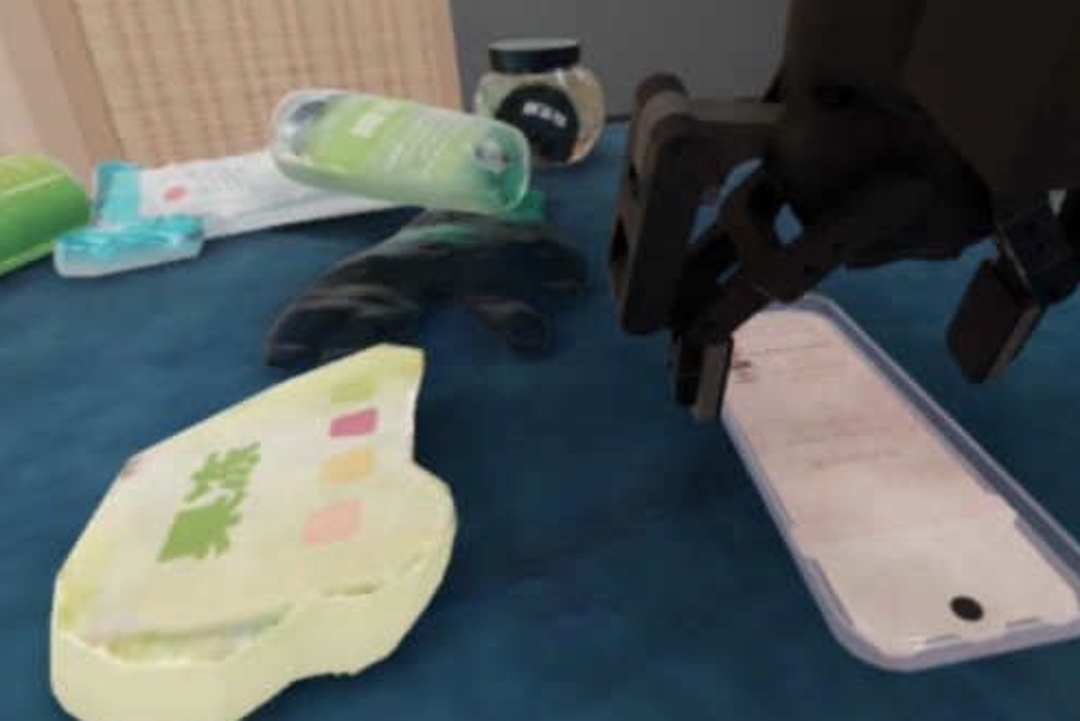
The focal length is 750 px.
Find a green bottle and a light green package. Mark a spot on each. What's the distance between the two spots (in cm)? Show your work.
Green bottle: pixel (461, 156), depth: about 37.8 cm
Light green package: pixel (158, 581), depth: about 16.5 cm
Gap across the image: about 13.4 cm
Depth gap = 37.8 - 16.5 = 21.3 cm
Total distance = sqrt(gap across the image^2 + depth gap^2) = sqrt(13.4^2 + 21.3^2) = 25.2 cm
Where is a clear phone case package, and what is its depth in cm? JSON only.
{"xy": [986, 566], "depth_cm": 18.0}
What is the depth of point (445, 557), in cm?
18.1
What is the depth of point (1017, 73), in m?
0.078
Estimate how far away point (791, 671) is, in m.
0.167
